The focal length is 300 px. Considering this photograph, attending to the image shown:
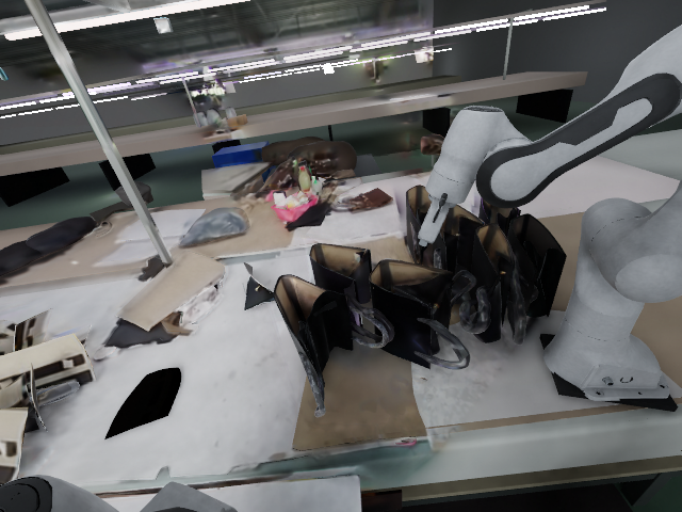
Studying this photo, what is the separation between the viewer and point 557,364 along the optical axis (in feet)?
2.295

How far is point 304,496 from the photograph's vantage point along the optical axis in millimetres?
599

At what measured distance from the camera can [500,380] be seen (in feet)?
2.390

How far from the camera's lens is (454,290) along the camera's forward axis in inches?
40.38

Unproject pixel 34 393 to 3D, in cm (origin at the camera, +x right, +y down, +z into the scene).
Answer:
(-78.0, 34.8, 76.6)

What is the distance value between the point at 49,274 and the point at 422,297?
6.203 ft

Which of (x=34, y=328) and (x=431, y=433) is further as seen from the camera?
(x=34, y=328)

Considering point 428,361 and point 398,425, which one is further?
point 428,361

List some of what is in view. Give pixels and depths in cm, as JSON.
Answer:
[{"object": "brown cardboard sheet", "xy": [368, 400], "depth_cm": 73.2}, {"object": "black tote bag", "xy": [306, 305], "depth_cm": 86.2}, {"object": "black flap panel", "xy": [145, 397], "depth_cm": 82.2}]

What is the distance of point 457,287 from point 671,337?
1.722 feet

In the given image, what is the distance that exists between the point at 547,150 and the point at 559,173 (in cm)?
4.1

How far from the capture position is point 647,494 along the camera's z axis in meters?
1.018

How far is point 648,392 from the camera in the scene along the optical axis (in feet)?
2.094

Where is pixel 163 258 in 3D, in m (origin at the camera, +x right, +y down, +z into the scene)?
(-0.807, 0.012, 1.370)

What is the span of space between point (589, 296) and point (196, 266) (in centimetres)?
140.4

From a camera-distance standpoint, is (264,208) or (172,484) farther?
(264,208)

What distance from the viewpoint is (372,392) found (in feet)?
2.459

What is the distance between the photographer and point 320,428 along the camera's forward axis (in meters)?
0.691
